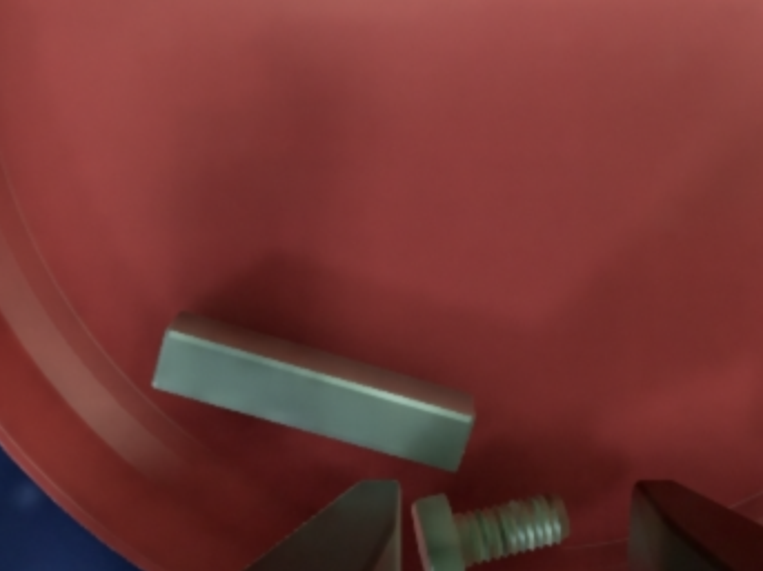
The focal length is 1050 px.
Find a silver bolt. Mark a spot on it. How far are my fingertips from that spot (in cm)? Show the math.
Where the fingertips would meet: pixel (514, 530), depth ~ 10.9 cm
Silver bolt: pixel (503, 525), depth ~ 11.2 cm
Forward = object depth - fingertip depth = 11.2 - 10.9 = 0.3 cm
Right of the fingertips ~ -0.1 cm
Down from the fingertips ~ 0.0 cm
Distance = sqrt(forward**2 + right**2 + down**2) = sqrt(0.3**2 + (-0.1)**2 + 0.0**2) = 0.3 cm
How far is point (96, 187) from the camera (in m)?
0.109
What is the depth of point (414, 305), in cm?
11.3
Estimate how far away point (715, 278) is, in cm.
11.2
